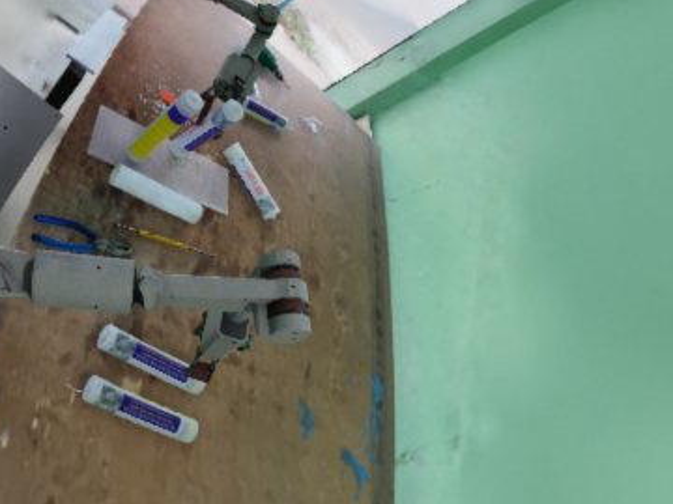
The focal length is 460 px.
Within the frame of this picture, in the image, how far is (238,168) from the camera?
1165mm

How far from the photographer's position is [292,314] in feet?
1.48

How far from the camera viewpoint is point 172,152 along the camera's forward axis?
100.0 cm

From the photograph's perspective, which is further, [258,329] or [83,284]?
[258,329]

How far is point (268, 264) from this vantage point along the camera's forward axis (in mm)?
481

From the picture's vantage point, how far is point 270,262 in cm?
48.1

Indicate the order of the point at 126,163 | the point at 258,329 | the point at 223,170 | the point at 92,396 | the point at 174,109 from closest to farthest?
1. the point at 258,329
2. the point at 92,396
3. the point at 174,109
4. the point at 126,163
5. the point at 223,170

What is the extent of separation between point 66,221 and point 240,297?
1.606 ft

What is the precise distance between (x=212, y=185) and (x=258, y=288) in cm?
70.8

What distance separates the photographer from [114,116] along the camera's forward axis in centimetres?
90.0

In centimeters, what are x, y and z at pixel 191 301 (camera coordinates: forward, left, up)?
(42.7, 14.0, -5.0)

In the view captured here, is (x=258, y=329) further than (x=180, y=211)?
No

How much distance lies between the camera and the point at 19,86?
43.99 inches

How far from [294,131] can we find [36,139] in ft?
2.74

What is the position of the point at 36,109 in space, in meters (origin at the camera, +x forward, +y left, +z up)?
(1.156, 0.930, 0.434)

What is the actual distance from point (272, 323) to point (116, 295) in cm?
15.4

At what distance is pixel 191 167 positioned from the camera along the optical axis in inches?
41.51

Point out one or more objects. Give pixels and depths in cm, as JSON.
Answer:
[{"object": "blue handled pliers", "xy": [118, 249], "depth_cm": 80.2}, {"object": "sealant tube", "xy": [172, 118], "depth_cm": 82.2}]
